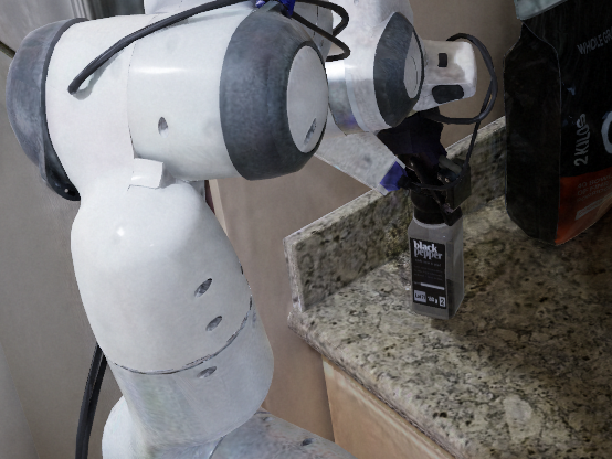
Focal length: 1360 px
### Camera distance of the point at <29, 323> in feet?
7.0

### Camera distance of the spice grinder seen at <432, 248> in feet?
5.0

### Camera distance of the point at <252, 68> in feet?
2.7

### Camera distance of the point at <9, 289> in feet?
7.1

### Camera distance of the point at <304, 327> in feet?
5.5

